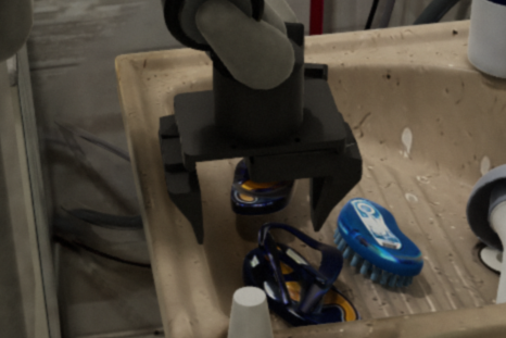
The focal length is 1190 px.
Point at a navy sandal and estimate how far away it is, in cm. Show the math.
Position in the image: (303, 288)
Endpoints: (247, 254), (354, 306)
Apparent span = √((354 − 247)² + (306 − 254)²) = 119 px
True span ≈ 10.7 cm
Distance from the camera = focal length × true span / apparent span = 1190 × 10.7 / 119 = 107.0 cm
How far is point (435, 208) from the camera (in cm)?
124.8
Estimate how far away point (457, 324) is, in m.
0.901
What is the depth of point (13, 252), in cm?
78.5
